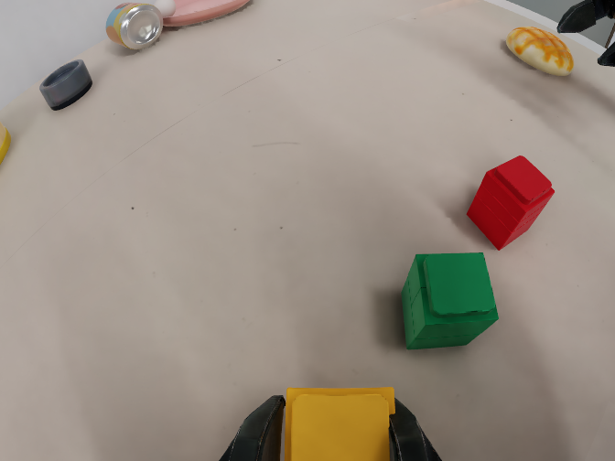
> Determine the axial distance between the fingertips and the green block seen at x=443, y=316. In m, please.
0.026 metres
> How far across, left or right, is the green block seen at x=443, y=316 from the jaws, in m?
0.040 metres to the right
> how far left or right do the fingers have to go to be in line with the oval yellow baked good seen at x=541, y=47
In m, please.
0.242 metres to the right
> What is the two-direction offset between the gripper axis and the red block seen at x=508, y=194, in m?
0.088 metres to the right / 0.048 metres up
